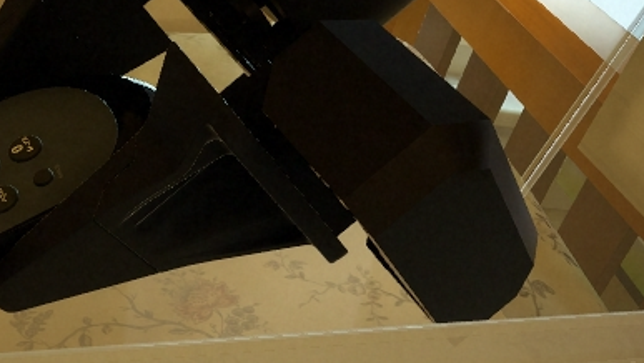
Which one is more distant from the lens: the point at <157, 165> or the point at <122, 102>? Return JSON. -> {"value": "point at <122, 102>"}
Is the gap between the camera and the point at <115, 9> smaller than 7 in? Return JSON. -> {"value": false}
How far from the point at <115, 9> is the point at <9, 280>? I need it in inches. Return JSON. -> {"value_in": 3.4}
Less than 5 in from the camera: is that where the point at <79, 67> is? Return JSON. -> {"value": false}
